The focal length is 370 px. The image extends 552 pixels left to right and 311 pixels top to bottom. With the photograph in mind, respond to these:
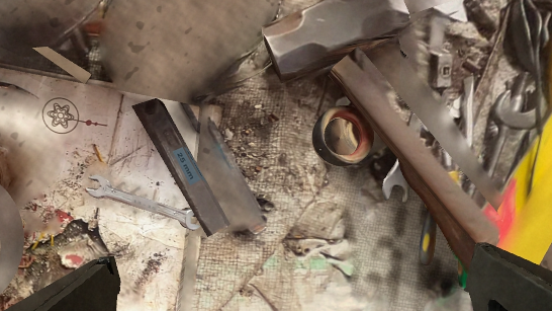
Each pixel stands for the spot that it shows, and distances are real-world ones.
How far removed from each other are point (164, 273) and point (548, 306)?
13.55 inches

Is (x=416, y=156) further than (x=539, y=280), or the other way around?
(x=416, y=156)

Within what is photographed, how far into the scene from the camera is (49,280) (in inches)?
14.20

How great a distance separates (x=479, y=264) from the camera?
0.289 ft

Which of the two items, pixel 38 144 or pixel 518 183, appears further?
pixel 38 144

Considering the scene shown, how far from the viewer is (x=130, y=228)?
362 mm

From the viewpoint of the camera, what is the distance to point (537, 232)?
0.873ft

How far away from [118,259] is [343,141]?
248 millimetres

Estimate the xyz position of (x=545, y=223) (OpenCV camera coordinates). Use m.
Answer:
(0.194, 0.049, 0.262)

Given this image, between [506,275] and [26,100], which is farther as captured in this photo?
[26,100]

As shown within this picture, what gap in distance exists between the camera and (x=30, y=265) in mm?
362

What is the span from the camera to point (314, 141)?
354 millimetres

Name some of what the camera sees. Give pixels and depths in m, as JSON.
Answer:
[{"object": "dark metal bar", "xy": [195, 190], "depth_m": 0.344}, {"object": "silver spanner", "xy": [157, 208], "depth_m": 0.359}, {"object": "flat tan strip", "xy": [79, 71], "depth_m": 0.384}]

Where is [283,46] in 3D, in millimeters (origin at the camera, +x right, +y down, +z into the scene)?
(7, -98, 337)

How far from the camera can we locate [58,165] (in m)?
0.37

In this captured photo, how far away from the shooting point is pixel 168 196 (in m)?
0.36

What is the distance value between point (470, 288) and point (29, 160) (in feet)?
1.31

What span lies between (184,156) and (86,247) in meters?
0.13
